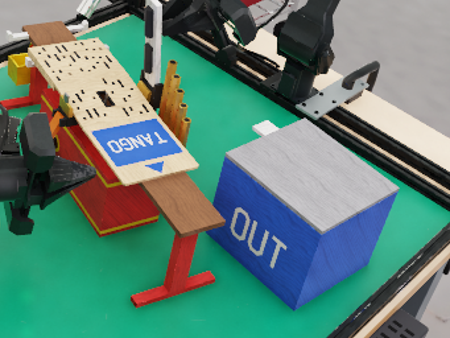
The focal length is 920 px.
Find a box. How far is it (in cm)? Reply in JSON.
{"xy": [281, 225], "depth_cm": 118.1}
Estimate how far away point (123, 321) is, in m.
1.150
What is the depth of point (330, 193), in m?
1.192
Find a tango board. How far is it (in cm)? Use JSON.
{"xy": [81, 69], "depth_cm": 129.0}
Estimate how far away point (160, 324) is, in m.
1.158
